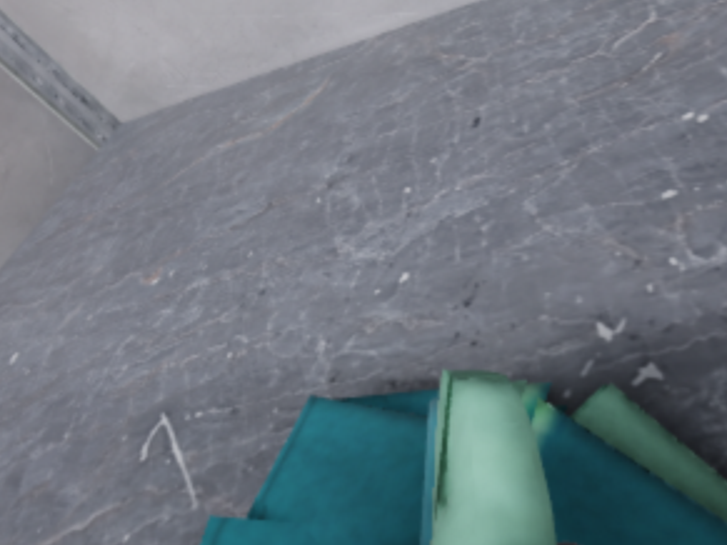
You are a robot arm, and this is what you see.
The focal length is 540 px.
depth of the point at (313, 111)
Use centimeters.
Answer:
46 centimetres.
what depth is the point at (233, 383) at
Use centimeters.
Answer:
31 centimetres.
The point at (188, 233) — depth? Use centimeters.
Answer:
44 centimetres.
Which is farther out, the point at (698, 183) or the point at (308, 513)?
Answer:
The point at (698, 183).
